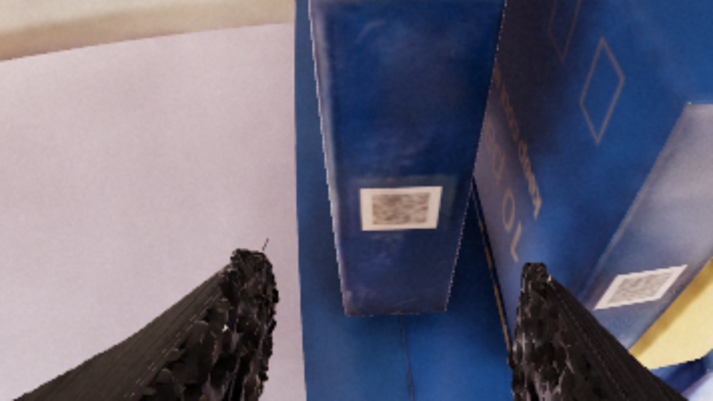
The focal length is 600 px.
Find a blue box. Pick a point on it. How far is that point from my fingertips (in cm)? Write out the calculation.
Where the fingertips would meet: pixel (393, 288), depth ≈ 10.1 cm
Blue box: pixel (415, 97), depth ≈ 9.1 cm
Forward = object depth − fingertip depth = 9.1 − 10.1 = -1.0 cm
Right of the fingertips ≈ 0.4 cm
Down from the fingertips ≈ -3.1 cm
Straight-line distance = √(forward² + right² + down²) = √((-1.0)² + 0.4² + (-3.1)²) = 3.3 cm
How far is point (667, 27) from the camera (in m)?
0.073
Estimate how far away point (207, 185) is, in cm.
30.1
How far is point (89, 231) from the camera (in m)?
0.280
